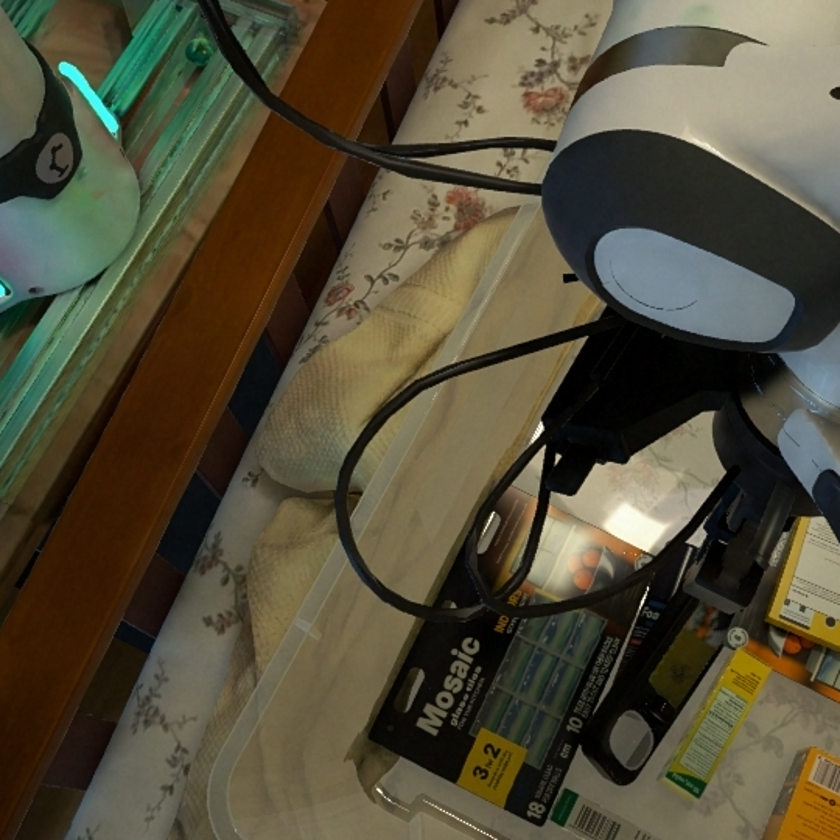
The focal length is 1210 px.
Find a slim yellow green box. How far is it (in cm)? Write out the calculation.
Pixel: (679, 770)
Edge pixels: (675, 793), (754, 656)
Size in the image = √((754 − 675)² + (793 − 656)²) = 158 px
True size ≈ 10.4 cm
Depth = focal length × true size ÷ size in the image = 1210 × 10.4 ÷ 158 = 79.6 cm
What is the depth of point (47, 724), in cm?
72.6
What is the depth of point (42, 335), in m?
0.867
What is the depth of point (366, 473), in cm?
82.9
